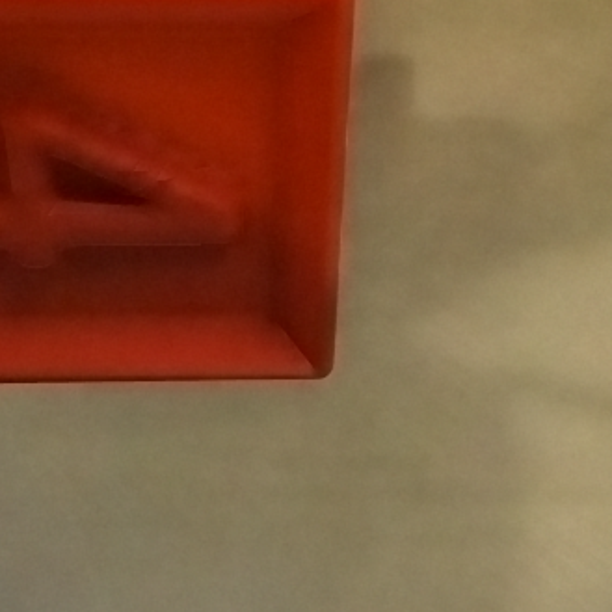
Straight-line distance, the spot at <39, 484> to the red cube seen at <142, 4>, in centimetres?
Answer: Approx. 15 cm.
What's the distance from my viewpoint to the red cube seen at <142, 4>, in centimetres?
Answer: Approx. 12 cm.
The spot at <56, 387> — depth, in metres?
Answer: Approx. 0.24 m.
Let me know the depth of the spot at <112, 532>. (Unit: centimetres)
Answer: Approx. 26 cm.
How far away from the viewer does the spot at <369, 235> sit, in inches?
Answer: Approx. 8 in.
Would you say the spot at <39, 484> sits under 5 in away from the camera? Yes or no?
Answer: No.
